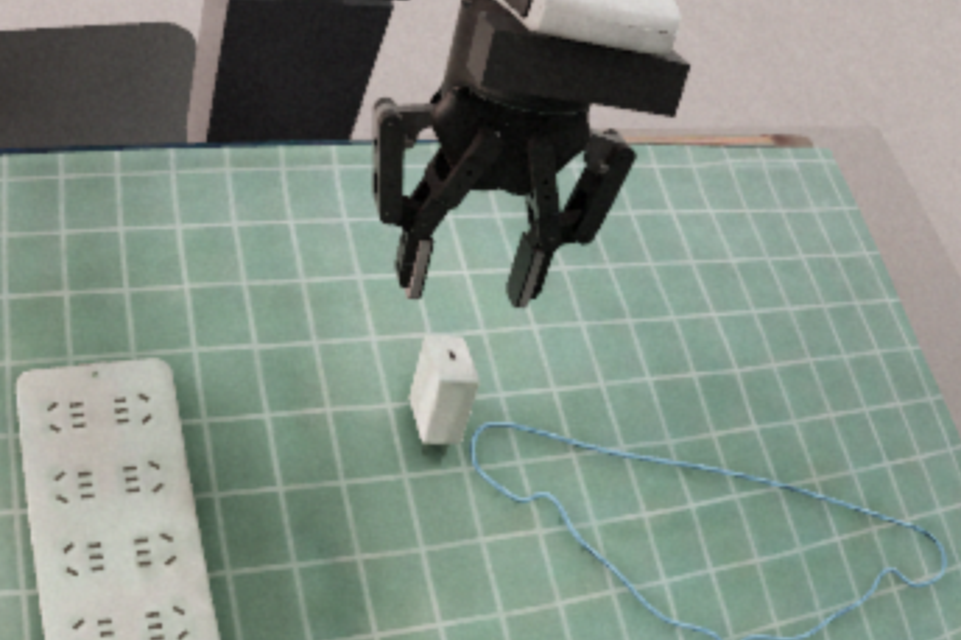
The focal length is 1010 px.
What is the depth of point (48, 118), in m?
1.328
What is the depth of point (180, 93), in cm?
140.1
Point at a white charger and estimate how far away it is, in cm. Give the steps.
Pixel: (451, 409)
Edge pixels: (431, 443), (457, 338)
Size in the image = √((457 - 431)² + (443 - 338)²) = 108 px
Real size ≈ 6.5 cm
Depth = focal length × real size / size in the image = 1010 × 6.5 / 108 = 60.8 cm
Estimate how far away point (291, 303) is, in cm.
65.0
